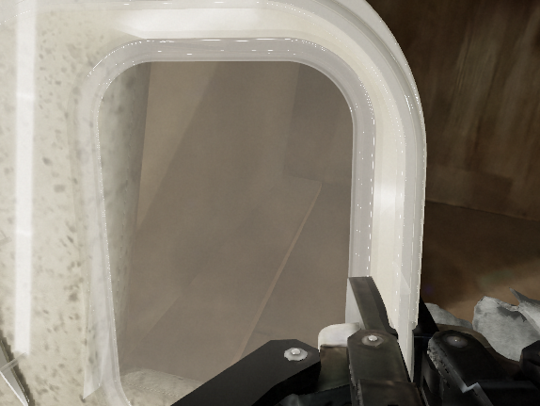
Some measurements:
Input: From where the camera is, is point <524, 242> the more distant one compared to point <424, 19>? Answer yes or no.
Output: No.
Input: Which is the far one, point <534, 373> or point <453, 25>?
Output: Point <453, 25>.
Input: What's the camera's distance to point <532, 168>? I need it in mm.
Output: 1038 mm.
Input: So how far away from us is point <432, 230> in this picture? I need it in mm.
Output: 822 mm.
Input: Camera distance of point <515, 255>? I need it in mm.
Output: 760 mm.
